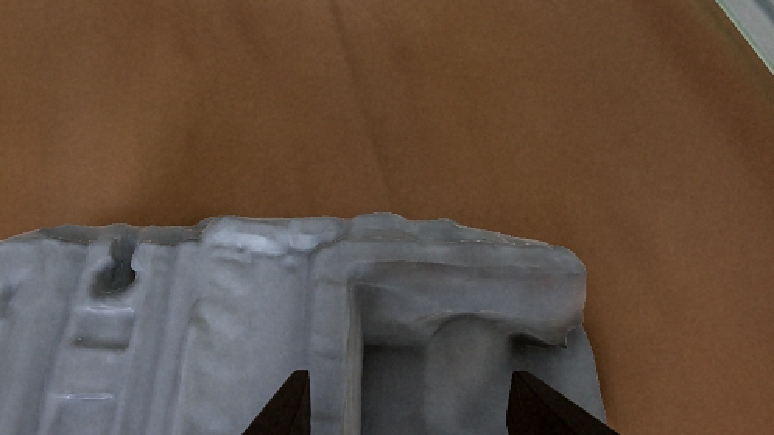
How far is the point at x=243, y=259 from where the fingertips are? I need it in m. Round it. 0.06 meters
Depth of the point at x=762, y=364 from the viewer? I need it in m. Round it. 0.22 meters
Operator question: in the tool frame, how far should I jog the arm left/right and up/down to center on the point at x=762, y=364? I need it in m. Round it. 0.15 meters to the right / 0.06 meters down
